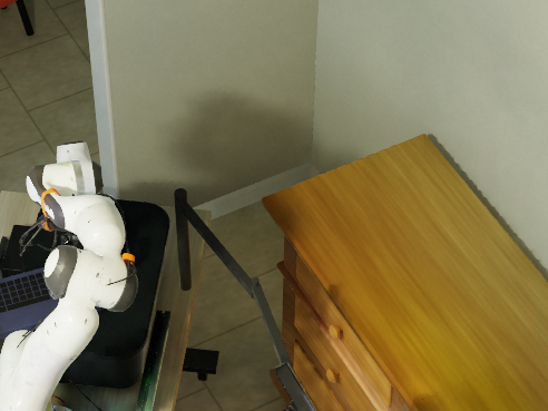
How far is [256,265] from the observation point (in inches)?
217.93

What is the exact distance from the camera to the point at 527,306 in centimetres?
433.3

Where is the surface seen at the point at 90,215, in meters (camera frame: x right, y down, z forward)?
(-0.415, 0.023, 3.753)

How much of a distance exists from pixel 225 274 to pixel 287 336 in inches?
23.94

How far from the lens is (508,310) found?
4.33 metres

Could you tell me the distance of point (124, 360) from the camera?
164.88 inches

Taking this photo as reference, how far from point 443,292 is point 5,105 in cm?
226.5

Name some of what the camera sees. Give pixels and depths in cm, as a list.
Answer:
- wooden furniture (320,389): 483.5 cm

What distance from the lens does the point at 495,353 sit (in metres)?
4.23

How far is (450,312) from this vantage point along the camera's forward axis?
431.9cm

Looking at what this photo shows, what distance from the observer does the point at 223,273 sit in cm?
551.1

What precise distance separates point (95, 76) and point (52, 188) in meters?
1.18

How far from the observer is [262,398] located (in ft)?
17.00

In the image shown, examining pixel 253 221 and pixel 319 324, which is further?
pixel 253 221

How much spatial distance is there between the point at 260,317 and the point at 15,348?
1631 mm

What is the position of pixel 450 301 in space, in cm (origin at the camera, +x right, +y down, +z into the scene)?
(46.5, 25.2, 434.3)

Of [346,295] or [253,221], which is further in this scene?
[253,221]
